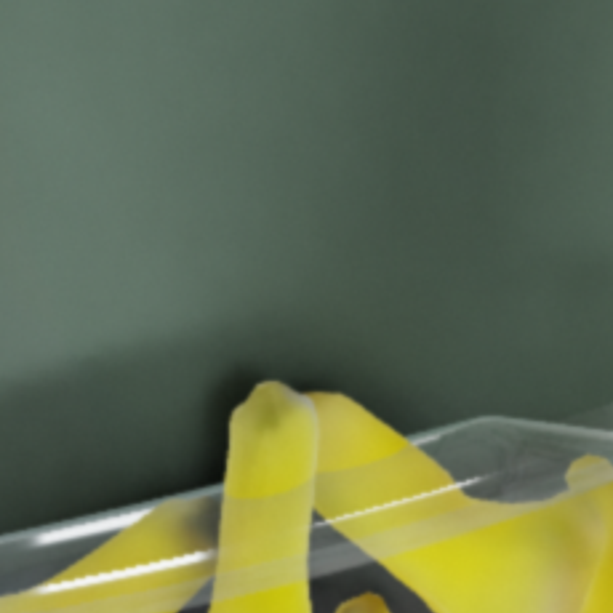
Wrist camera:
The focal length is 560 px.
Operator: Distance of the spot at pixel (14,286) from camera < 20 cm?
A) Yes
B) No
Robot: A)
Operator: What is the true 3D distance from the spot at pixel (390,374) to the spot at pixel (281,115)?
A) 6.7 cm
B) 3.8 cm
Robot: B)
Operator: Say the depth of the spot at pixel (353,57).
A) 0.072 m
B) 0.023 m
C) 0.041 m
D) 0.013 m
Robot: A)
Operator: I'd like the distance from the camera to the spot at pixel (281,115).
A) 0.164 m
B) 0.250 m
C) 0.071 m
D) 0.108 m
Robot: C)
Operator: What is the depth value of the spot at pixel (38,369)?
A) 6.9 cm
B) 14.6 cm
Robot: A)
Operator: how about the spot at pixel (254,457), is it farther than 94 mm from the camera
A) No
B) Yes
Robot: A)
